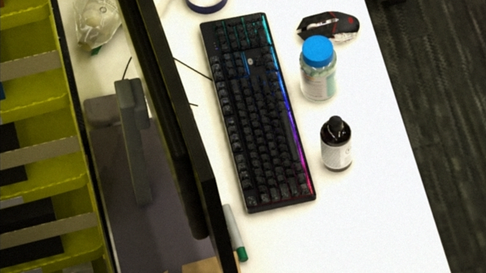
### What's the depth to the black monitor? Give it in centimetres. No need to be exact. Write numbers in words.
four hundred twenty-two centimetres

### Teleop here, how wide is the black lit keyboard so I can set the jaws? Give it in centimetres. No need to be exact. Write numbers in words.
thirteen centimetres

### i need the depth for the black lit keyboard
Give it in centimetres. No need to be exact. Write numbers in words.
four hundred thirty-two centimetres

### Taking depth into account, what's the distance between the black monitor at pixel x=163, y=225 and the black lit keyboard at pixel x=272, y=120? Give it in centimetres. No need to be exact. Write numbers in words.
thirty centimetres

